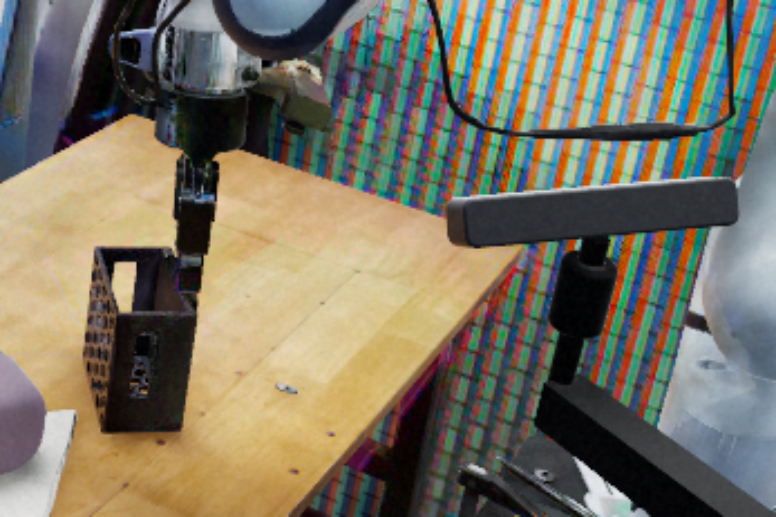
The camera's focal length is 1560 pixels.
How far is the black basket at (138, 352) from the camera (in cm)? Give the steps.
Physical span: about 19.0 cm
Endpoints: (129, 433), (150, 246)
Apparent span = sqrt((150 - 129)^2 + (433 - 246)^2) = 188 px
Distance from the camera = focal length * physical span / apparent span = 1560 * 19.0 / 188 = 157.7 cm
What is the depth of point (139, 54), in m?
1.270
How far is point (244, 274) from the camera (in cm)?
183.5
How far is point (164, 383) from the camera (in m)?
1.488
